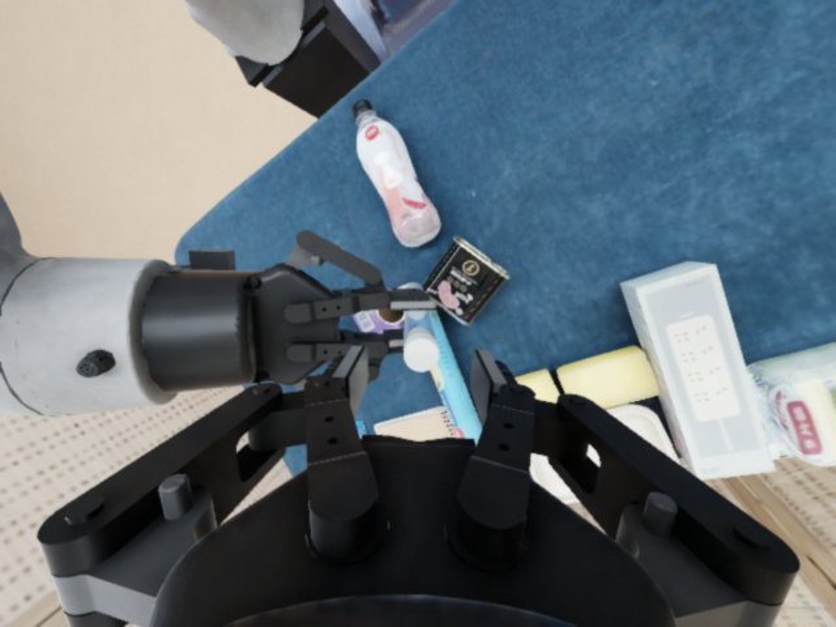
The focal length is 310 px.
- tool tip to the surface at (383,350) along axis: 7.4 cm
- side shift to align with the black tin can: Right by 6.0 cm
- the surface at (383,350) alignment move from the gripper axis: Left by 2.7 cm, down by 2.0 cm
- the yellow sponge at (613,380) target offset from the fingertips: Right by 26.1 cm, down by 13.2 cm, forward by 24.9 cm
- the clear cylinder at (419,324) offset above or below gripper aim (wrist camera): Up by 0.8 cm
